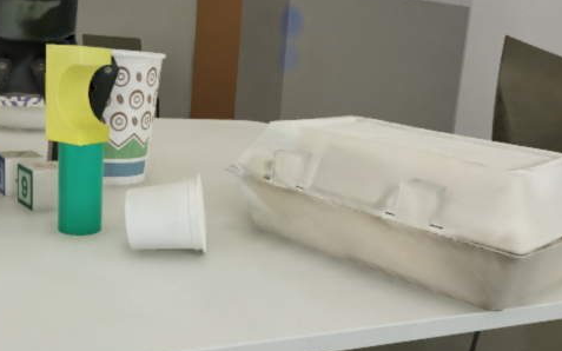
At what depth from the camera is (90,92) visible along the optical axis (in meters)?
0.514

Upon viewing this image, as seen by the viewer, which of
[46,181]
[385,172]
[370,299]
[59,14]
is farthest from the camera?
[46,181]

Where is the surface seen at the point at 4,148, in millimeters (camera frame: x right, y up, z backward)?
(-293, 28, -694)

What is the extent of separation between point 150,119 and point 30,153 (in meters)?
0.106

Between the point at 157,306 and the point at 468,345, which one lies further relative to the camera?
the point at 468,345

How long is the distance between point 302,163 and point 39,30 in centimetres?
19.7

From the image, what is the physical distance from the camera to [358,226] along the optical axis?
1.298ft

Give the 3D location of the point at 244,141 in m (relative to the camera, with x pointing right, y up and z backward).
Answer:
(-0.048, 0.044, -0.868)

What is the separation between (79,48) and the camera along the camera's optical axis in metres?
0.400

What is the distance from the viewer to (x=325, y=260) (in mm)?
419

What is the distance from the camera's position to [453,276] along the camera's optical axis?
36.0 centimetres

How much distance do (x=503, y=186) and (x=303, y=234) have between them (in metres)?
0.145

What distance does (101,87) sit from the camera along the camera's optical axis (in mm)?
503

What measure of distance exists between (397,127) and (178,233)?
0.641 ft

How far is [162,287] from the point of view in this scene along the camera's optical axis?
0.354m

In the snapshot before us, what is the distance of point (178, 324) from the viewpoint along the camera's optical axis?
1.022ft
